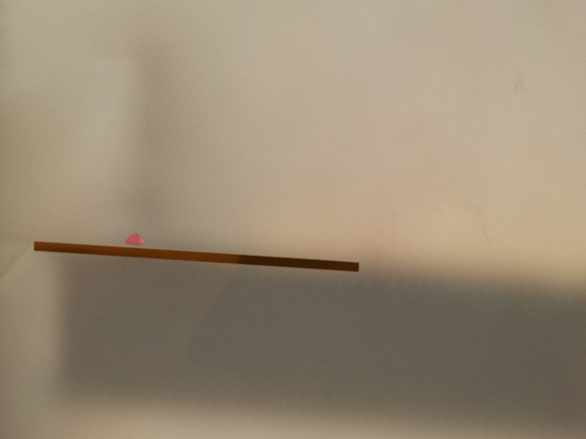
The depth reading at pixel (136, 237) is 3.62 m.
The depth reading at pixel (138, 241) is 3.62 m.
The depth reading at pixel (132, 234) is 3.63 m.
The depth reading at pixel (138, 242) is 3.62 m.
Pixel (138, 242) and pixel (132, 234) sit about 0.02 m from each other.
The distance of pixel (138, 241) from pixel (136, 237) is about 0.01 m.
